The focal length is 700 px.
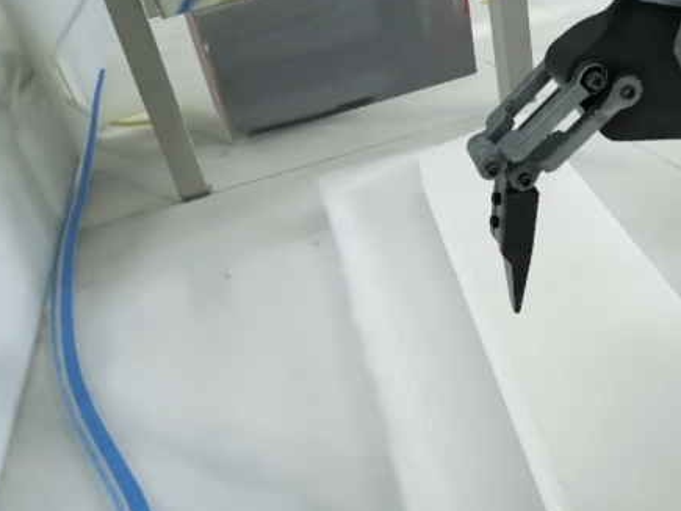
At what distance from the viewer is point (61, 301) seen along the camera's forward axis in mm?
540

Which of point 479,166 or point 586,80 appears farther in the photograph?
point 479,166

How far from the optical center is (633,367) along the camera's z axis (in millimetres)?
307

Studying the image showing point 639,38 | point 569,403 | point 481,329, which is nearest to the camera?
point 639,38

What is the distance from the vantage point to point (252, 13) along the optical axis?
74.7 cm

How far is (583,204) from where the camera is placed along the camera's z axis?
0.444m

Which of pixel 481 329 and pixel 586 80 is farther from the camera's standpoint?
pixel 481 329

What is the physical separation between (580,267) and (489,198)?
111mm

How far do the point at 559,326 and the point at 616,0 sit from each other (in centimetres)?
16.5

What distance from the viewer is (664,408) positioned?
0.282 m

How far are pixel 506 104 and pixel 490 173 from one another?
1.31 inches

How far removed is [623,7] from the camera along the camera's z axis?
0.752 feet

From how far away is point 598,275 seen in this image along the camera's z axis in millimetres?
374

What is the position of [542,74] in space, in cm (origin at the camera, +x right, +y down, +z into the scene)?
(7.6, -6.8, 25.7)

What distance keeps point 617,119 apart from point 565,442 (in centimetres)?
13.1

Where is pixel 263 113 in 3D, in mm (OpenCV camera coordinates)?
(-83, -157, 795)

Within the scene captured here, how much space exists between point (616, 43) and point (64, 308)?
0.433m

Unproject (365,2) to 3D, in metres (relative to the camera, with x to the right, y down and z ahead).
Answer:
(0.029, -0.276, 0.773)

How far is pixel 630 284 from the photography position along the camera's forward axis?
0.360 metres

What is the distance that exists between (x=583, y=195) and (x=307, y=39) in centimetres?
42.1

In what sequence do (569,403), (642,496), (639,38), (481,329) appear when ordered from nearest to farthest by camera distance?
(639,38), (642,496), (569,403), (481,329)

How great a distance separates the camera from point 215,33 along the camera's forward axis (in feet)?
2.447
